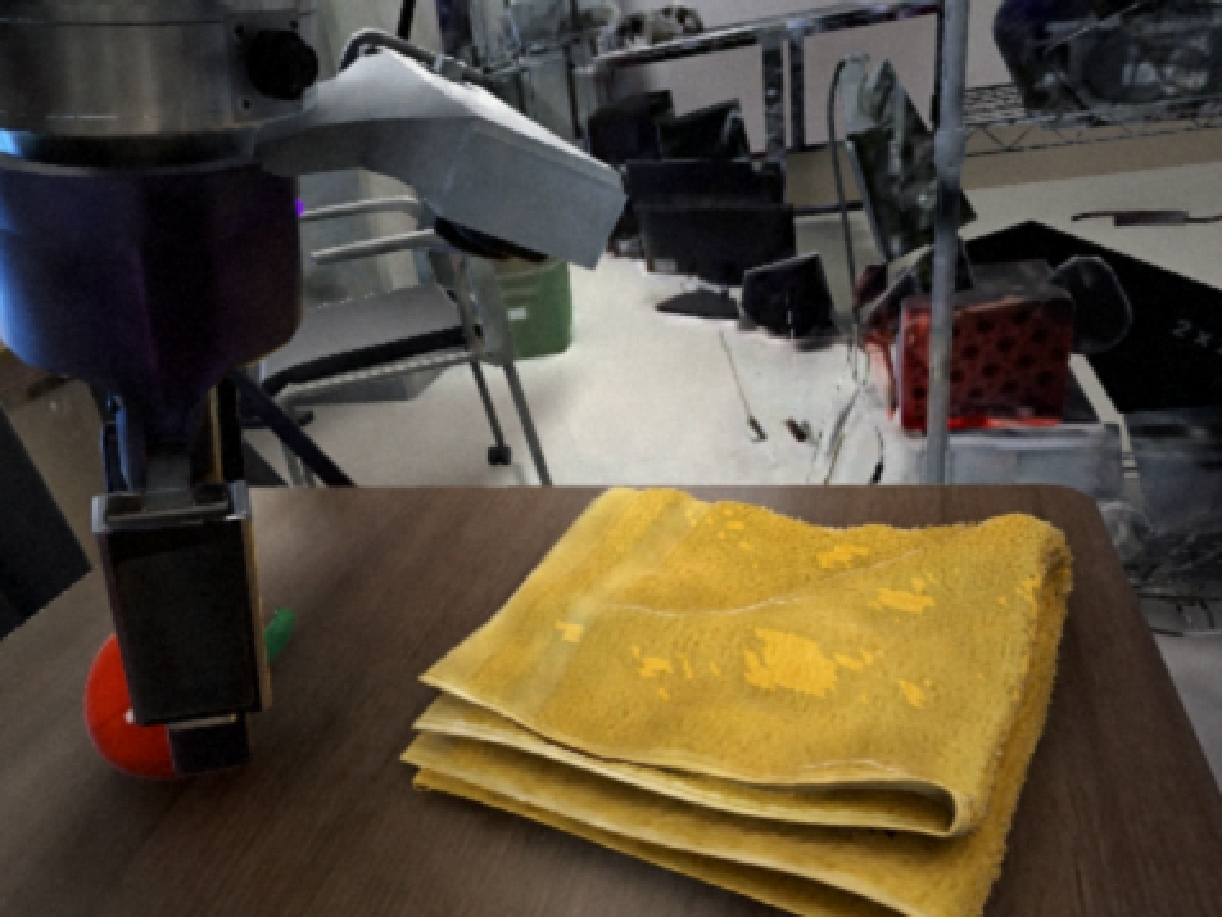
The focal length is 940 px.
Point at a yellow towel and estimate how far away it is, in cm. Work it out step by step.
Location: (635, 681)
Edge pixels: (521, 583), (1029, 757)
Size in pixels = √((1029 - 521)² + (757 - 583)²) = 537 px
Physical size ≈ 16.9 cm
Depth = focal length · physical size / size in pixels = 940 · 16.9 / 537 = 29.6 cm
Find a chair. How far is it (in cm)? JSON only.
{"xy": [291, 368], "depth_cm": 166.0}
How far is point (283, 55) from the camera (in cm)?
18.6
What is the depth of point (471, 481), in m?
2.268
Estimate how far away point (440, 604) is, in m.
0.391
